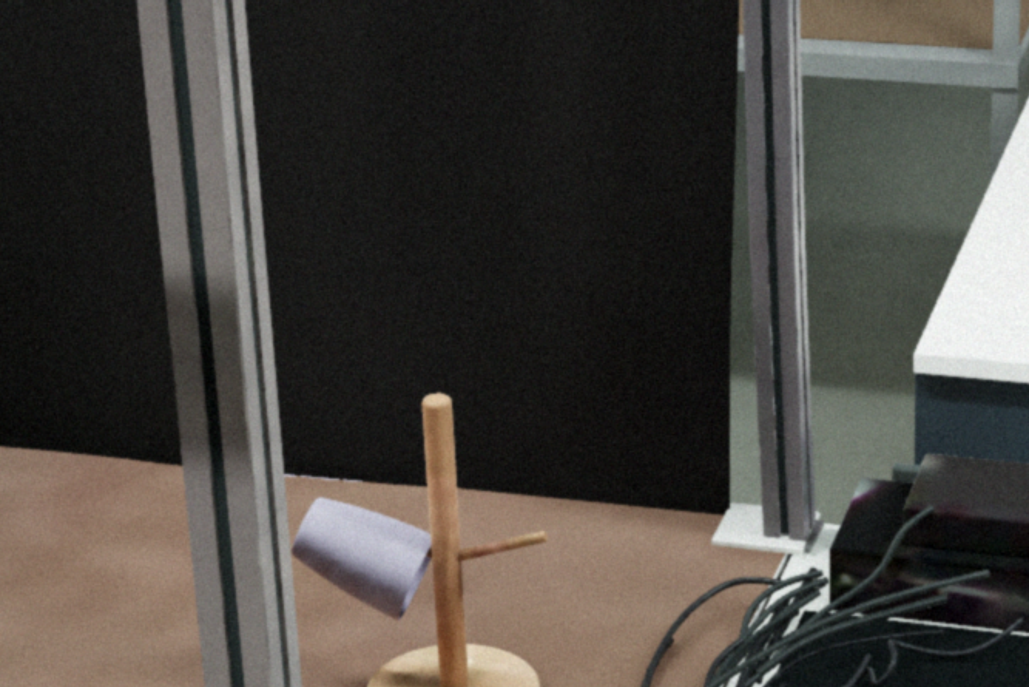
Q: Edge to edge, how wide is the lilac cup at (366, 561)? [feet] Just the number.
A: 0.2
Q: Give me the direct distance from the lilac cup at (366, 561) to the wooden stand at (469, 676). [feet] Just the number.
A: 0.5
